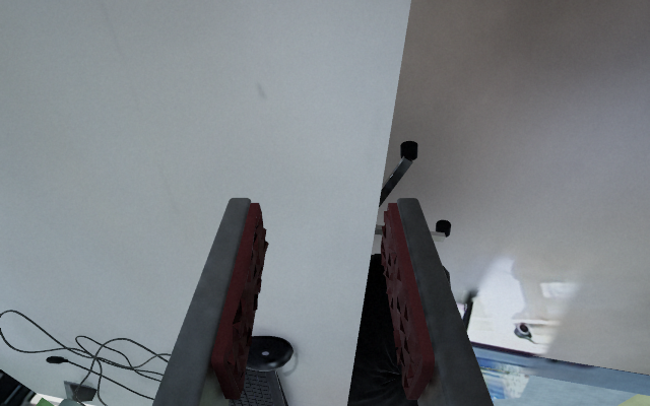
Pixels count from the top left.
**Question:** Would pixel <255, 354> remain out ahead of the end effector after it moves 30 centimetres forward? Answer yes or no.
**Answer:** no

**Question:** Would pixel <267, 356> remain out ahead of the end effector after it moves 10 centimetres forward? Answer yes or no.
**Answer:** yes

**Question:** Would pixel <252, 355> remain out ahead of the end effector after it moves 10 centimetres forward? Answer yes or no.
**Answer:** yes

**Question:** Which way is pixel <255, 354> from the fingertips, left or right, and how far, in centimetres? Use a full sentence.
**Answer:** To be in line with pixel <255, 354>, the fingertips should slide 9.5 centimetres left.

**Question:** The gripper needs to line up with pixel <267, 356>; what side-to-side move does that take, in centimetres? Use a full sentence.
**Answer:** The side offset from the fingertips to pixel <267, 356> works out to 7.8 centimetres left.

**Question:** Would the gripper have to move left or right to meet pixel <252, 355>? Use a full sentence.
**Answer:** To line up with pixel <252, 355>, the gripper must shift left.

